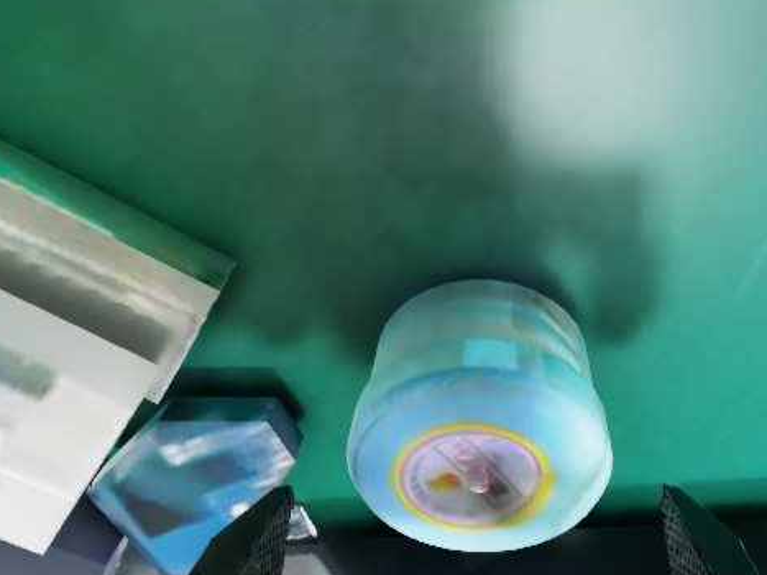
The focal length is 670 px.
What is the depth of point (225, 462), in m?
0.162
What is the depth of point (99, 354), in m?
0.134
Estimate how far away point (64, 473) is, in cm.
12.1
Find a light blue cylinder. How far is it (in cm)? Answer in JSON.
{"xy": [478, 404], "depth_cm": 12.2}
